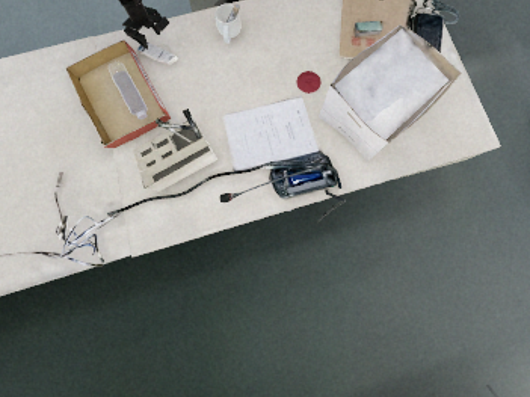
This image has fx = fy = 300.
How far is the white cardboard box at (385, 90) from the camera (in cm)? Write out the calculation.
True size: about 27.0 cm
Edges: (353, 58), (416, 121)
Size in the image = sqrt((416 - 353)^2 + (121 - 58)^2) = 89 px
Distance = focal length * true size / size in the image = 300 * 27.0 / 89 = 91.0 cm
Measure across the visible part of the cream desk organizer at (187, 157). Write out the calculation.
True size: about 22.9 cm
Edges: (140, 173), (205, 138)
Size in the image = sqrt((205 - 140)^2 + (173 - 138)^2) = 74 px
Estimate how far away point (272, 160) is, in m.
1.044
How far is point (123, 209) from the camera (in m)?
0.991
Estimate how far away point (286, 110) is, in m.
1.090
